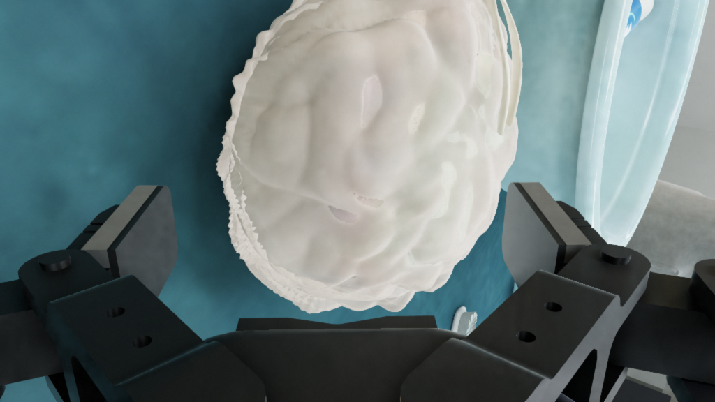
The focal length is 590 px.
relative depth the bath puff at (411, 179) wrt the point at (559, 238) (inches) = 1.7
larger camera distance the point at (518, 63) or the point at (473, 357) = point at (518, 63)
camera-to-point at (466, 366) distance (inches) = 2.7
the point at (660, 78) camera range (inches) = 16.8
depth to the point at (72, 356) (inches) = 3.3
the point at (316, 328) z-depth (inches) = 3.6
est. distance the point at (473, 357) to the bath puff at (411, 179) (inches) = 3.7
est. distance the point at (518, 63) to the point at (72, 356) (inches) = 6.1
